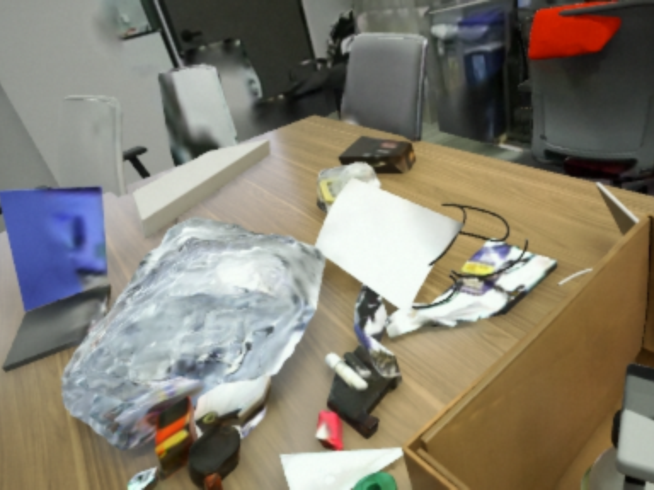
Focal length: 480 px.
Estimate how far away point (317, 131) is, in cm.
188.0
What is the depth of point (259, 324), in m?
0.614
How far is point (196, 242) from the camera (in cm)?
74.1
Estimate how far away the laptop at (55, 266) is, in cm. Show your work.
Real size ≈ 34.0 cm
Edge pixels: (54, 189), (57, 353)
Size in pixels = sqrt((57 - 54)^2 + (353 - 189)^2) = 164 px
Depth = focal length * real size / size in pixels = 480 * 34.0 / 164 = 99.5 cm
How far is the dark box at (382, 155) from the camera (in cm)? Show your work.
Real size ≈ 21.3 cm
Edge pixels: (344, 151), (415, 160)
Size in pixels = sqrt((415 - 344)^2 + (160 - 151)^2) = 72 px
Depth = focal length * real size / size in pixels = 480 * 21.3 / 72 = 142.0 cm
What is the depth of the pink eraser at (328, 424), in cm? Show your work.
Real size ≈ 4.7 cm
Edge pixels: (328, 411), (328, 448)
Size in pixels = 448 - 411 = 37 px
Depth = focal length * real size / size in pixels = 480 * 4.7 / 37 = 61.0 cm
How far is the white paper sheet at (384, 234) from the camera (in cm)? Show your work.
Real size ≈ 17.3 cm
Edge pixels: (356, 278), (407, 201)
Size in pixels = sqrt((407 - 356)^2 + (278 - 201)^2) = 92 px
Depth = focal length * real size / size in pixels = 480 * 17.3 / 92 = 90.3 cm
